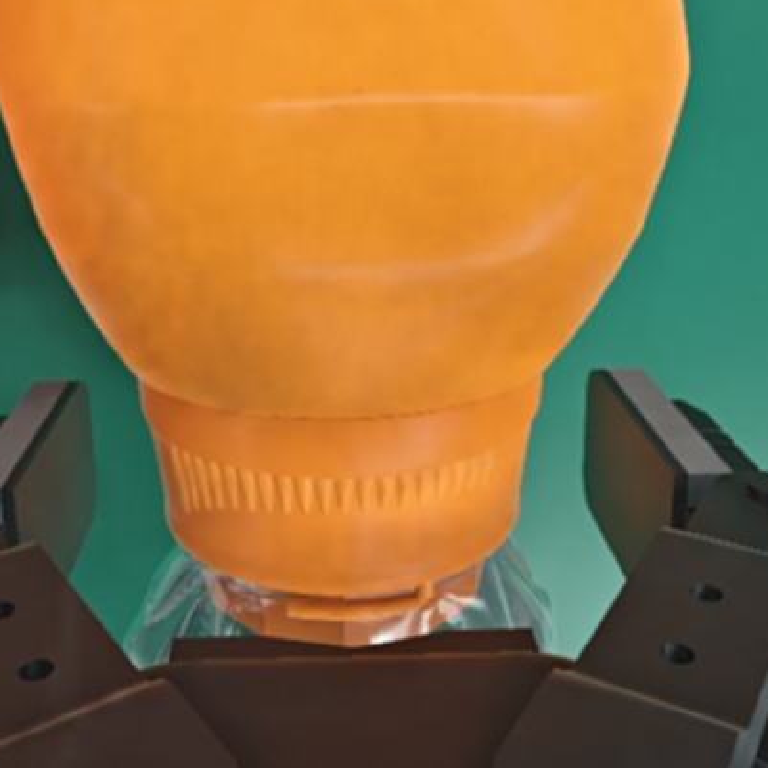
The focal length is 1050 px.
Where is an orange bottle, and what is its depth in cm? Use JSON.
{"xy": [255, 45], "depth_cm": 10.3}
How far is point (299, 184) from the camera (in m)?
0.103
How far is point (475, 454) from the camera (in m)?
0.127
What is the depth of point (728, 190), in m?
0.179
